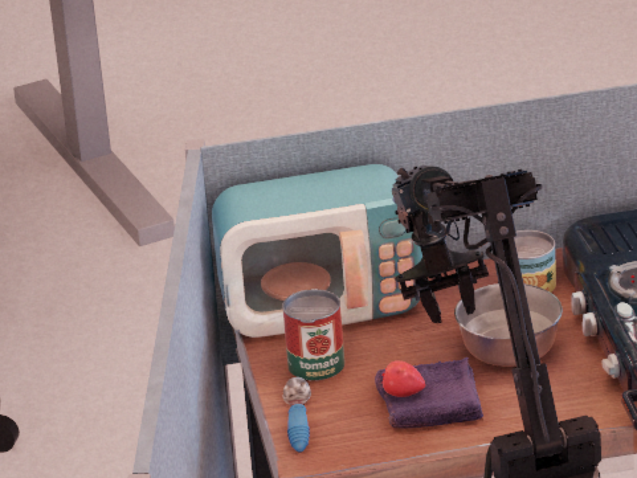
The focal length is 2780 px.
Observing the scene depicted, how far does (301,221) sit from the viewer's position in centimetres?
315.7

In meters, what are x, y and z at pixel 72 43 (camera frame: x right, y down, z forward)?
(-0.441, -0.351, 4.965)

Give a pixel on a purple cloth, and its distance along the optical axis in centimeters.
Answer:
(437, 408), 304.3 centimeters

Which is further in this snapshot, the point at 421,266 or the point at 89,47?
the point at 89,47

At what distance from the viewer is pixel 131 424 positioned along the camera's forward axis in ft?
14.384

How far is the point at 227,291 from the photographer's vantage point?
3.186 metres

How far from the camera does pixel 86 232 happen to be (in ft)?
16.158

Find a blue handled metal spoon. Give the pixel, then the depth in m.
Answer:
(295, 425), 3.034 m

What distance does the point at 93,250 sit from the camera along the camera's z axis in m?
4.866

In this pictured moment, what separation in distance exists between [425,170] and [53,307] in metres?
1.829

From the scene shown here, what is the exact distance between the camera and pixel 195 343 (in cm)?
308.9

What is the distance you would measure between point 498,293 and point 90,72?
76.41 inches

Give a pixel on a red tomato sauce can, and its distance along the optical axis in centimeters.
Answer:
(323, 358), 312.6 centimeters

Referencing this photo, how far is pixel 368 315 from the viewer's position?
3.234m

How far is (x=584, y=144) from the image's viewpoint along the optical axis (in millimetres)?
3305

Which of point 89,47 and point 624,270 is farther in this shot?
point 89,47

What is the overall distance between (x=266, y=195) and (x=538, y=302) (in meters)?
0.334

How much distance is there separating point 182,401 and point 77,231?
2013 mm

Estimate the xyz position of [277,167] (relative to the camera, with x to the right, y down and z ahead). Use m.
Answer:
(-0.048, -0.083, 3.246)
